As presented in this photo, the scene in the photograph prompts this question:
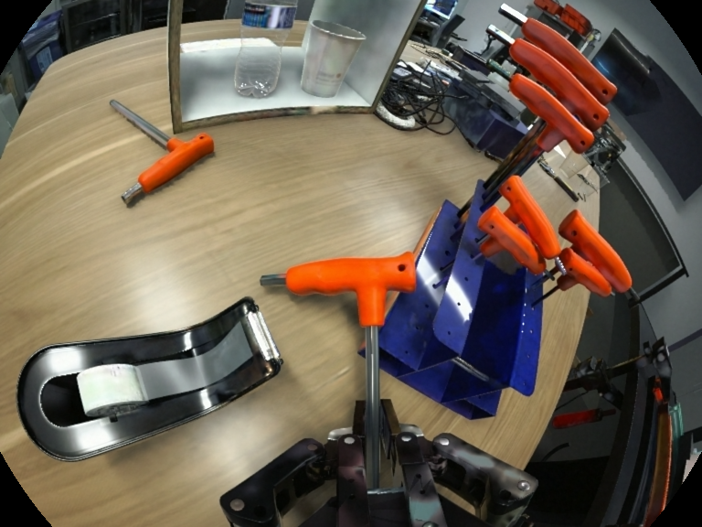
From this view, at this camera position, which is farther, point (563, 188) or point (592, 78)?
point (563, 188)

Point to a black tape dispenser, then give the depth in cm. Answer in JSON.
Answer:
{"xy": [132, 394], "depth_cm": 9.4}

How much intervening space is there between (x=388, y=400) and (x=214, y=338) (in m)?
0.110

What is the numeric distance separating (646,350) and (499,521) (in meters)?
0.309

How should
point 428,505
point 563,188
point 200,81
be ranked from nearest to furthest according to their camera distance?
point 428,505, point 200,81, point 563,188

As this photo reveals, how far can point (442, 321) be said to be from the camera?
0.471ft

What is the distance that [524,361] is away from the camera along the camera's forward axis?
14.9 centimetres

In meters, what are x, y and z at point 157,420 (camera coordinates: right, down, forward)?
(-0.098, 0.079, 0.098)

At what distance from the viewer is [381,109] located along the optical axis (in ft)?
1.338

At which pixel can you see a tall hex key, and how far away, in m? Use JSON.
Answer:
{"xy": [549, 74], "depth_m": 0.124}

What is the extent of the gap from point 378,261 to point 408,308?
0.048 meters

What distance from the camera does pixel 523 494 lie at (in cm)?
6.5

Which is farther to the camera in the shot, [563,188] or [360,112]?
[563,188]

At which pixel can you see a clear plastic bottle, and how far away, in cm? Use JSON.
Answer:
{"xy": [260, 58], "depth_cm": 26.2}

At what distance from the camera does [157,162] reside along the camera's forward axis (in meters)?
0.207

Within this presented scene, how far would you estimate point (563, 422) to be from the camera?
29.0cm

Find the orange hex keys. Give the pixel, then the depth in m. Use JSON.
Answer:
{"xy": [588, 240], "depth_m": 0.131}

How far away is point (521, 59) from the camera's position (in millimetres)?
130

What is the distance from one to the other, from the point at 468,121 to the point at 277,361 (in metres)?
0.579

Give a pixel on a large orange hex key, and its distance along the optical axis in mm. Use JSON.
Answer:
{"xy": [168, 165], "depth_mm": 211}

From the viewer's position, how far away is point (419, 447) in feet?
0.349

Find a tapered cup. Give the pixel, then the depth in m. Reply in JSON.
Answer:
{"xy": [318, 67], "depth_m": 0.315}

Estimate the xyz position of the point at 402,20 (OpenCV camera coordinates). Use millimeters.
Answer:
(73, -343, 276)
